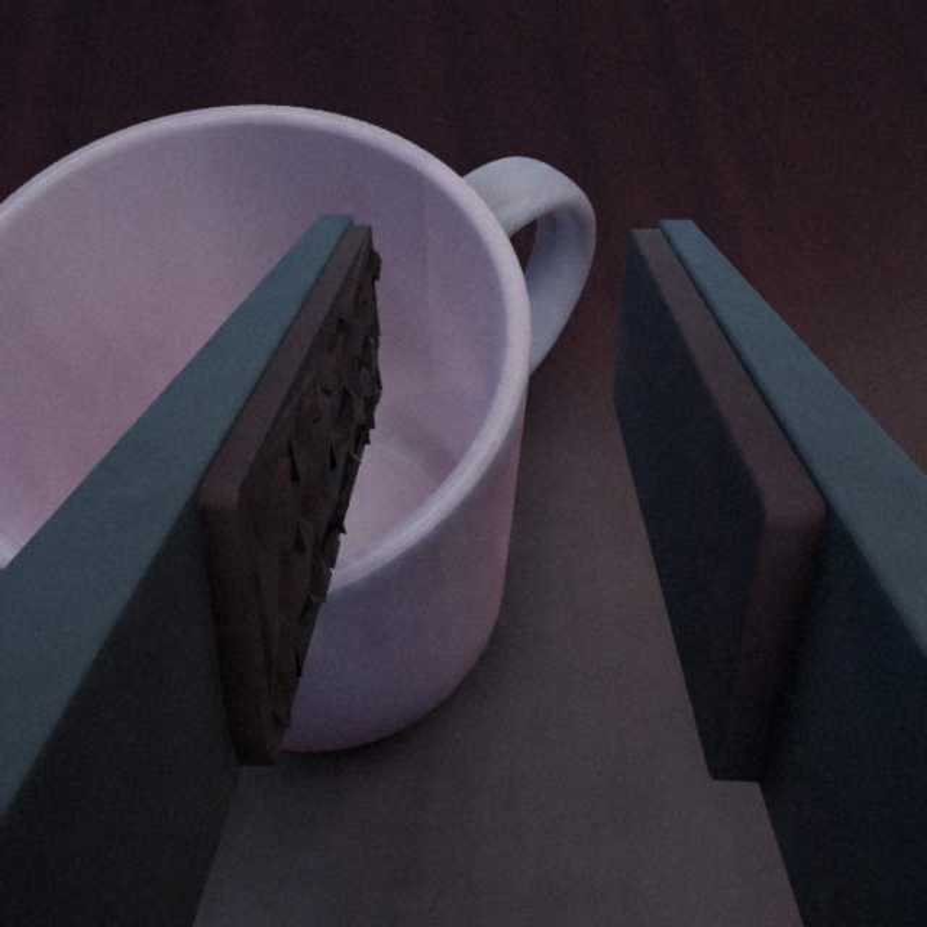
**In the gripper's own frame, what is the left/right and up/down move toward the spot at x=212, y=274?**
5.2 cm to the left, 1.7 cm down.

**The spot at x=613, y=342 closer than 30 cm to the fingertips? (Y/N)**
Y.

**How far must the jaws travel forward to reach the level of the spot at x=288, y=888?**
Approximately 2.2 cm.

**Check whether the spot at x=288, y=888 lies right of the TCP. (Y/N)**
N.

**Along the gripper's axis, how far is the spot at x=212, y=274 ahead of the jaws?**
Approximately 6.8 cm.

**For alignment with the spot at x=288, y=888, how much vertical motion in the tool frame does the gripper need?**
12.6 cm down.

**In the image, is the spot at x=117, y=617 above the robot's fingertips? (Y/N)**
N.

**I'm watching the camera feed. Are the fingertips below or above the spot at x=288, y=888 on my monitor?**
Above.

